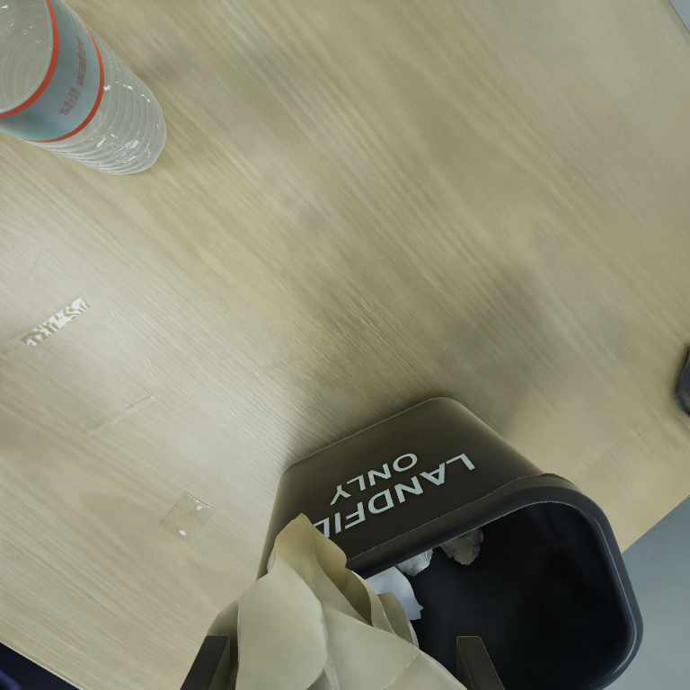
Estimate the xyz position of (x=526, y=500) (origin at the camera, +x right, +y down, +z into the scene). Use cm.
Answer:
(7.9, 6.8, 18.1)

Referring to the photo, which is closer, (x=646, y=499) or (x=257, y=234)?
(x=257, y=234)

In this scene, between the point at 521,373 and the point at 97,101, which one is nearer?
the point at 97,101

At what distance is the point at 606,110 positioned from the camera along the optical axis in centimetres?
30.6

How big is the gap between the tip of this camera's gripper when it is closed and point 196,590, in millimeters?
294

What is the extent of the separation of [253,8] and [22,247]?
229mm

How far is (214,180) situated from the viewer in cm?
29.4

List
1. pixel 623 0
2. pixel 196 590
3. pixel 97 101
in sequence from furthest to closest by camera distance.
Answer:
pixel 196 590
pixel 623 0
pixel 97 101

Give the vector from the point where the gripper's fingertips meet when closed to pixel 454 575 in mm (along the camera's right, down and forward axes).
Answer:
(80, 67, 166)

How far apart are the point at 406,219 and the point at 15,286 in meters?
0.290

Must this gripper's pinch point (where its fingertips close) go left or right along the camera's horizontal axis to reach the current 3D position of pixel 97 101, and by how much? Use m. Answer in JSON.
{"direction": "left", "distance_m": 0.115}

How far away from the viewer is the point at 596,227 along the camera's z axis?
325 millimetres

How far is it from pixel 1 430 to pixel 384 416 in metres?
0.301

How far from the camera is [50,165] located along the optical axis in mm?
284

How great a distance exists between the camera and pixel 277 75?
283 mm

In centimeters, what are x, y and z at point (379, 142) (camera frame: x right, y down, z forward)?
(2.5, -14.6, 29.8)

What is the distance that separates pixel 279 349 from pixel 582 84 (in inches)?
11.73

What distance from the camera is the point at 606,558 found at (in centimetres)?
19.4

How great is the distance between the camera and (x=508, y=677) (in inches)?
8.97

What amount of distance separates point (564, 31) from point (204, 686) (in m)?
0.408

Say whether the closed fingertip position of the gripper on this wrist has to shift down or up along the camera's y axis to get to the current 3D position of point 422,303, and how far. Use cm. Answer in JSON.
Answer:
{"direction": "up", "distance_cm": 13.2}

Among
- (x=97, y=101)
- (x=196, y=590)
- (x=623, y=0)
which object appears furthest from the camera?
(x=196, y=590)

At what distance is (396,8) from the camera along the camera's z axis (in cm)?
28.0

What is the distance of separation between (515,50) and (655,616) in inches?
21.49

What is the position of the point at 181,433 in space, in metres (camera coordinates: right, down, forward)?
(-0.132, 0.072, 0.333)

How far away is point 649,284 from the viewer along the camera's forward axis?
33.9 centimetres

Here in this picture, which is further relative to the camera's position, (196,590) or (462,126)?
(196,590)
